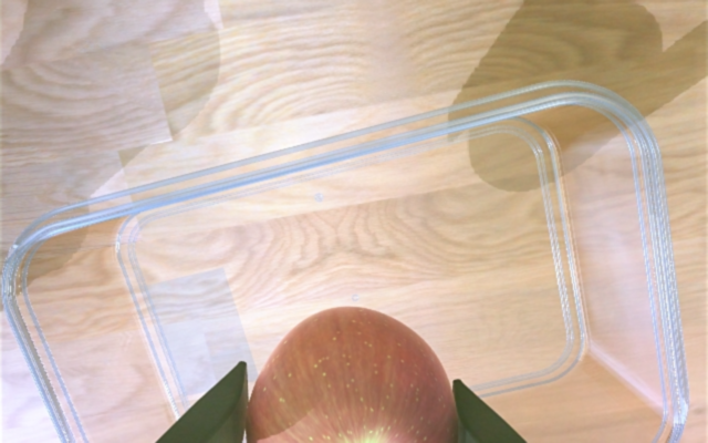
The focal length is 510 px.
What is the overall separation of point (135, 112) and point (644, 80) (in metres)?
0.266

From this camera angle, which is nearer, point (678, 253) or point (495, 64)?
point (495, 64)

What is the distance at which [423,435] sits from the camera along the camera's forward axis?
0.144m

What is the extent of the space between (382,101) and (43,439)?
0.944ft

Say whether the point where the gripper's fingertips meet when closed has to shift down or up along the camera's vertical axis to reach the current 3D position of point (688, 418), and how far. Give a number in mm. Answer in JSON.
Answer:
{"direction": "down", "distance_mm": 54}

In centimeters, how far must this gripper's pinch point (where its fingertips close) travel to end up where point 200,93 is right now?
17.5

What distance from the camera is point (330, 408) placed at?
0.142 metres

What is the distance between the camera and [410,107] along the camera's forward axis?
0.880ft

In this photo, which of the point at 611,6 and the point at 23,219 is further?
the point at 23,219

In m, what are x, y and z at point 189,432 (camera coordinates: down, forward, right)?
(0.061, 0.147, -0.047)

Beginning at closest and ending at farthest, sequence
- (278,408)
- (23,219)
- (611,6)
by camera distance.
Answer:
(278,408) < (611,6) < (23,219)

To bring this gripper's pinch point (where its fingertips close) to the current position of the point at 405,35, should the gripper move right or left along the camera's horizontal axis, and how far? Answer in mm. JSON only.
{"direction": "right", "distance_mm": 27}

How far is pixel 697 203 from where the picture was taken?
27.9 cm

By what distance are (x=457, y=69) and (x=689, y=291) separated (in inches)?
7.22

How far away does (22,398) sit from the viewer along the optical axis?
0.308m

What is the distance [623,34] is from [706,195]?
9.9 centimetres

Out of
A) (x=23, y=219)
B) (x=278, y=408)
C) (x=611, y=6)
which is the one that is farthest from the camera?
(x=23, y=219)

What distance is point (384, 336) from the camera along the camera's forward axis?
0.161 meters

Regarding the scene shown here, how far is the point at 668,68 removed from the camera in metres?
0.263

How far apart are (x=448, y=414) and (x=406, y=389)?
0.019m

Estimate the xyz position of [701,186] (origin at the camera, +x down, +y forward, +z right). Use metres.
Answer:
(-0.019, 0.277, 0.188)

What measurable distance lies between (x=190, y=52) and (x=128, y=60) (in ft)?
0.106

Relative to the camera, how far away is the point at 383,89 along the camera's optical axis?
0.266 m

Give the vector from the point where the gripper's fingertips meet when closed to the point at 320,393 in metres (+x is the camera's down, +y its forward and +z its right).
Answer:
(-0.016, -0.039, -0.009)

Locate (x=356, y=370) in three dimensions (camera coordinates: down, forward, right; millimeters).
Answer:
(43, 148, 1)

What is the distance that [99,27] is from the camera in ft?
0.853
